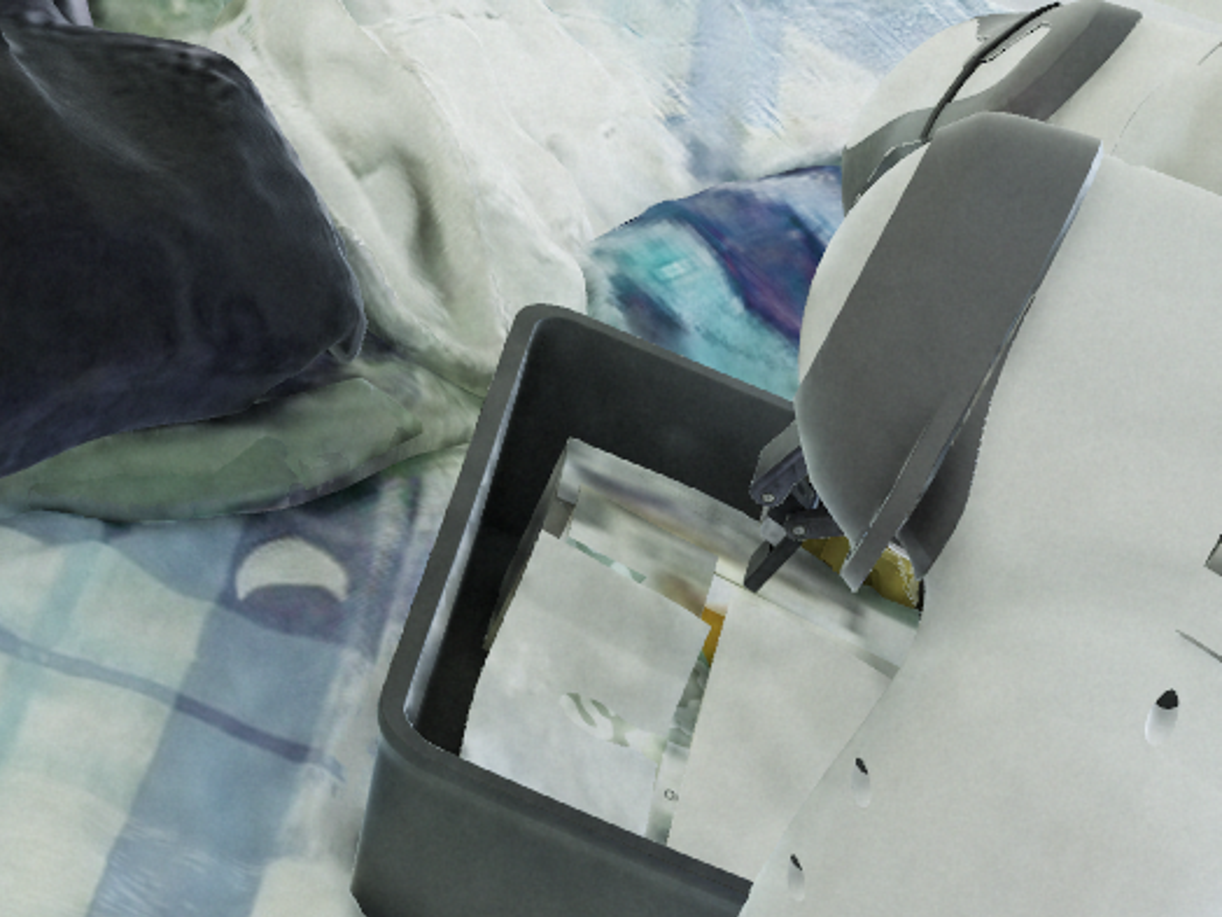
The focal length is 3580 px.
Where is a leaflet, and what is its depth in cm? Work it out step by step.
Pixel: (649, 547)
Opposite edges: (571, 513), (709, 587)
Size in the image = sqrt((709 - 571)^2 + (587 - 513)^2) = 157 px
Real size ≈ 6.7 cm
Distance = focal length * real size / size in the image = 3580 * 6.7 / 157 = 152.8 cm
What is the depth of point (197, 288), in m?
1.492
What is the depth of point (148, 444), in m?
1.555
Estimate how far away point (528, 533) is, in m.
1.601
